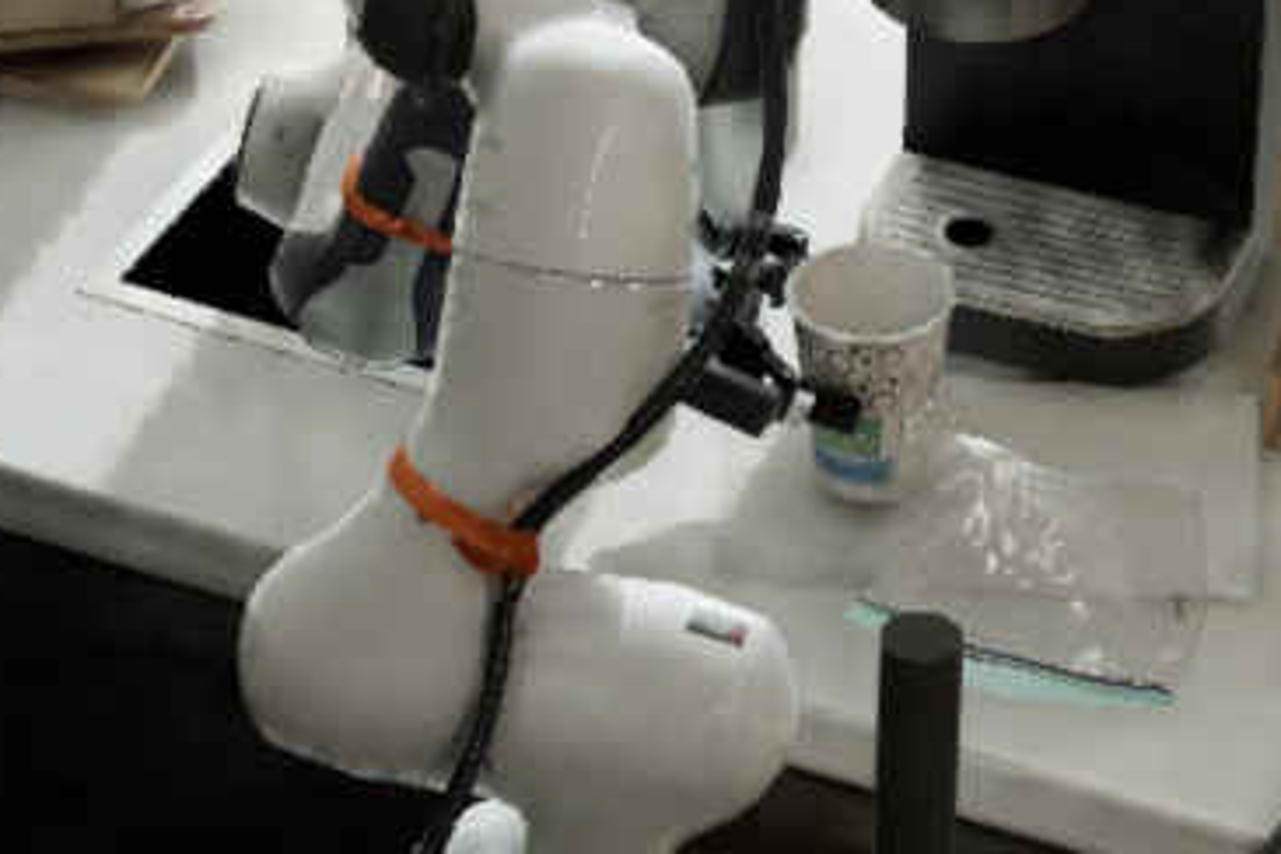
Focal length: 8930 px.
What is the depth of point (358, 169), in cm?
434.9
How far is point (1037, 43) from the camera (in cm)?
476.2
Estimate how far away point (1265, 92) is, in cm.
474.1
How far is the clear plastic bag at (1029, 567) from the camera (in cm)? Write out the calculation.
Real size ~ 15.6 cm
Edge pixels: (910, 523), (1199, 630)
Size in the image = sqrt((1199 - 910)**2 + (630 - 523)**2) = 308 px
Distance from the camera = focal length * real size / size in the image = 8930 * 15.6 / 308 = 452.3 cm
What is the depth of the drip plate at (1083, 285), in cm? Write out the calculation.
Real size ~ 20.2 cm
Edge pixels: (861, 211), (1221, 294)
Size in the image = sqrt((1221 - 861)**2 + (294 - 211)**2) = 369 px
Distance from the camera = focal length * real size / size in the image = 8930 * 20.2 / 369 = 488.9 cm
